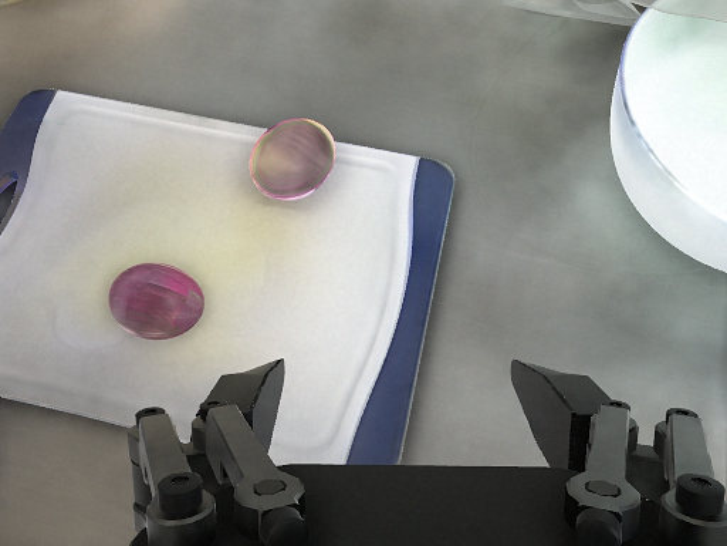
straight-line distance the surface at [12, 150] to the red onion at [164, 309] ... 16.8cm
the surface at [558, 47] depth beyond the surface at [137, 179] ... 5.8cm
the surface at [30, 533] to the surface at [60, 68] dist ... 30.7cm
camera-nearest of the surface at [60, 68] and the red onion at [164, 309] ... the red onion at [164, 309]
the surface at [162, 218] depth value ... 37.6cm
measured depth of the surface at [30, 533] ... 31.2cm
range to the surface at [457, 514] ... 10.2cm
